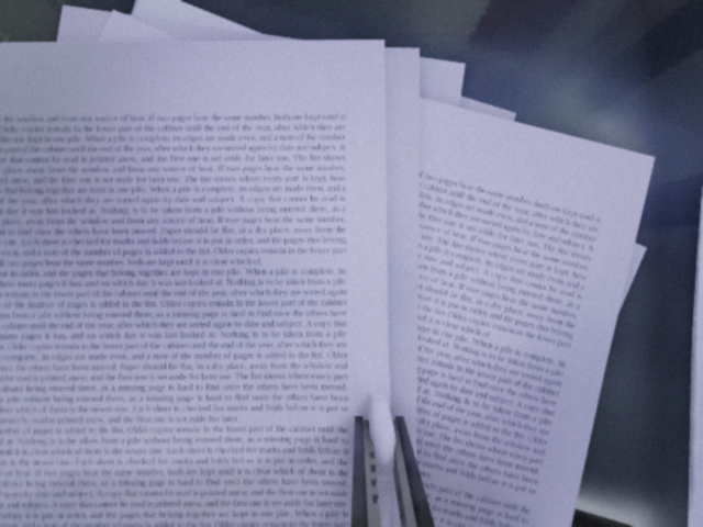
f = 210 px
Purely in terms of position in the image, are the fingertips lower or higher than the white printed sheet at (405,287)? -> In the image, the fingertips appear lower than the white printed sheet at (405,287).
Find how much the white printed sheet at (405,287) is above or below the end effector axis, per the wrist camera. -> It's 5.7 cm up.
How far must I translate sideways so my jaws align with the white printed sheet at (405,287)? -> 1.4 cm right, approximately.
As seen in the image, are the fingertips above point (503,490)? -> Yes.
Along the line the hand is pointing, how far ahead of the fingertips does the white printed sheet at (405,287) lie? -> 2.6 cm along the approach axis.
